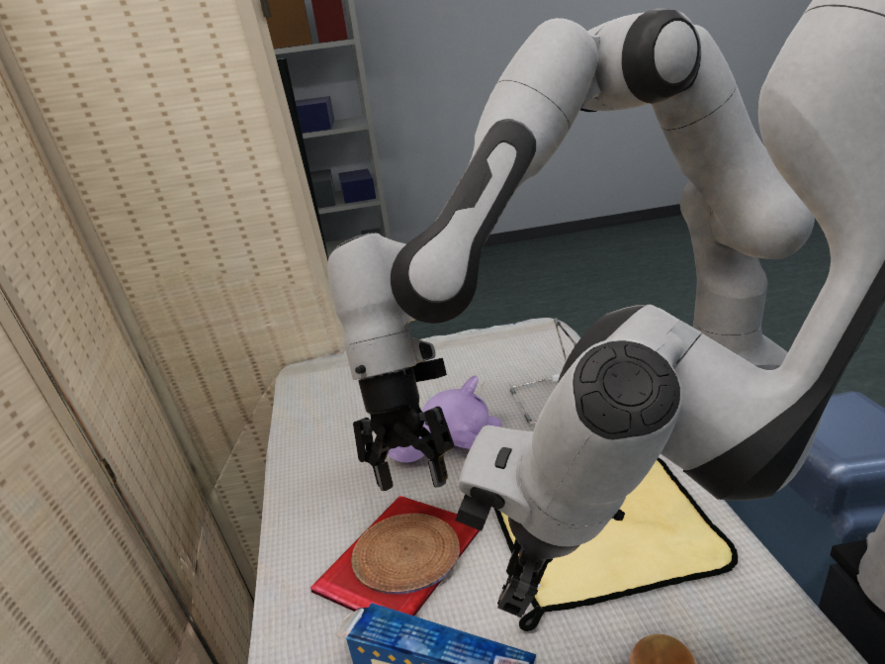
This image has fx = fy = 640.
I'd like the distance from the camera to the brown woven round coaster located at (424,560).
893mm
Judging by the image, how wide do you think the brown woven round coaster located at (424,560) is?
156mm
